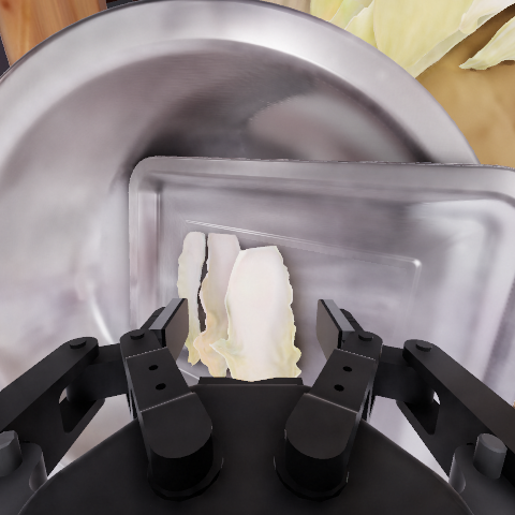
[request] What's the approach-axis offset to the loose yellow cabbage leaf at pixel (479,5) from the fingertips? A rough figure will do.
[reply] roughly 7 centimetres
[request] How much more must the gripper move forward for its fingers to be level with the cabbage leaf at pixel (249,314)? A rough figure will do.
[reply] roughly 4 centimetres
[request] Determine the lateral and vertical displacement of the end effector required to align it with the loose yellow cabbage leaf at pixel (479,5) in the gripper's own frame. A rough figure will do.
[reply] right by 14 centimetres / up by 18 centimetres
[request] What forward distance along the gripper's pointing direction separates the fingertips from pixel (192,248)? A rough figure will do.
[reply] roughly 9 centimetres
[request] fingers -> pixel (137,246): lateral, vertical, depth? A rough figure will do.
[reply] left by 10 centimetres / up by 2 centimetres / forward by 11 centimetres
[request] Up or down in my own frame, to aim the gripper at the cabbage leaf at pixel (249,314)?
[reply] down
